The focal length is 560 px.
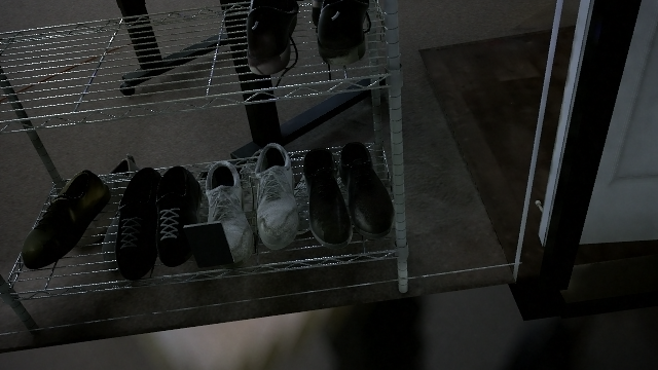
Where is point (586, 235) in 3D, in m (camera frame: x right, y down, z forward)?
(0.593, 0.117, 1.286)

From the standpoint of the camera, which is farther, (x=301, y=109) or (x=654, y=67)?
(x=301, y=109)

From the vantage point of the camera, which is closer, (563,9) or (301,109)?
(301,109)

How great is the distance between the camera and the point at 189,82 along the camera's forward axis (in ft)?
7.297

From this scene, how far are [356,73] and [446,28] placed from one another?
0.498 metres

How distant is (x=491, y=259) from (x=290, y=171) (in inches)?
21.17

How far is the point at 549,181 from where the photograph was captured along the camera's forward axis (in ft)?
4.018

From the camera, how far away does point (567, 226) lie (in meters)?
1.093

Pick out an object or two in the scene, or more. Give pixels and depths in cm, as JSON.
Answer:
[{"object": "dark shoe", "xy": [59, 242], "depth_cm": 129.5}, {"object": "wire shoe rack", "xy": [392, 81], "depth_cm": 95.5}, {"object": "black shoe", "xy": [272, 39], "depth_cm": 95.7}, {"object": "white trainer", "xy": [275, 212], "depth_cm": 126.1}, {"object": "dark trainer", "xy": [186, 191], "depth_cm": 132.5}]

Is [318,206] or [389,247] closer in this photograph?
[318,206]

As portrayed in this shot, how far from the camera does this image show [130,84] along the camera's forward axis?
2.141m

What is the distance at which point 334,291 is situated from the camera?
1.341 metres

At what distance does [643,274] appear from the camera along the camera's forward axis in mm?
1228

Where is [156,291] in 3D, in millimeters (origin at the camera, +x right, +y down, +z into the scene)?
(-433, 267, 1404)

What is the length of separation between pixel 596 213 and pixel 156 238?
3.213 feet

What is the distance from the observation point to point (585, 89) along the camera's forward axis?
93.3cm

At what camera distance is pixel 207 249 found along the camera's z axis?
3.750 ft

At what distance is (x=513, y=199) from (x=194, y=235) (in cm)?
87.5
